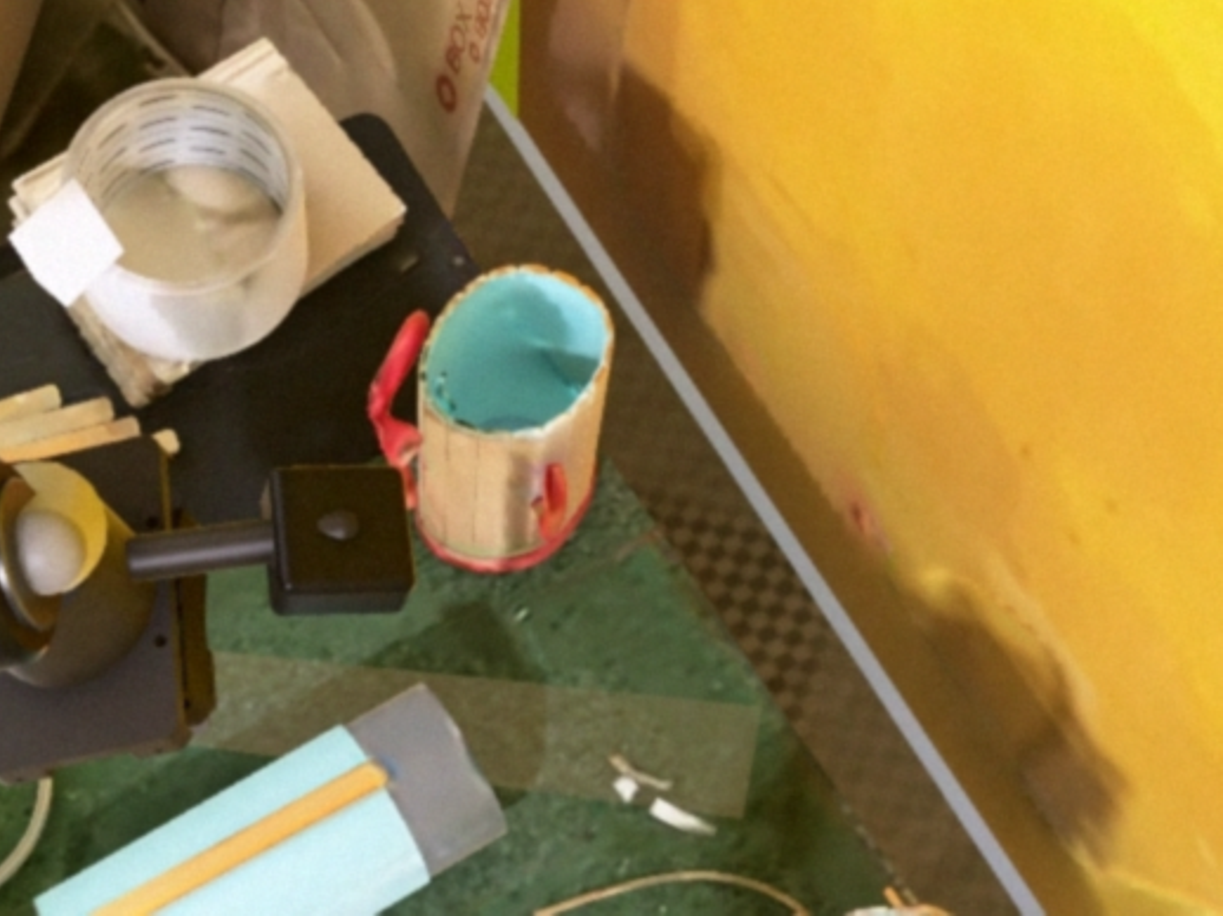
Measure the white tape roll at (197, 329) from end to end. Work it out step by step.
Physical span ≈ 11.1 cm
Edge pixels: (111, 331), (262, 102)
Span in the image = √((262 − 111)² + (331 − 102)²) = 274 px
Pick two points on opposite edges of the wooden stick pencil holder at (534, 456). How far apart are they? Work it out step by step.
Physical span ≈ 8.7 cm
Edge pixels: (368, 398), (599, 430)
Span in the image = √((599 − 368)² + (430 − 398)²) = 233 px
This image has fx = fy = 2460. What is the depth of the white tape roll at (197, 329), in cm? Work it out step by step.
Depth = focal length × physical span ÷ span in the image = 2460 × 11.1 ÷ 274 = 99.7 cm
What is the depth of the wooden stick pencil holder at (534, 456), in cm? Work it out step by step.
Depth = focal length × physical span ÷ span in the image = 2460 × 8.7 ÷ 233 = 91.9 cm
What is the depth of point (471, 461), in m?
0.897
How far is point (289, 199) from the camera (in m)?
0.966
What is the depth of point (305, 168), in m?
1.041
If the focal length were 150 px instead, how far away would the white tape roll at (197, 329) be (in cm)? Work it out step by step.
Depth = focal length × physical span ÷ span in the image = 150 × 11.1 ÷ 274 = 6.1 cm
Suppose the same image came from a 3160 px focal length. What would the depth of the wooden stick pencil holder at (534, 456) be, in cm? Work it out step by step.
Depth = focal length × physical span ÷ span in the image = 3160 × 8.7 ÷ 233 = 118.0 cm
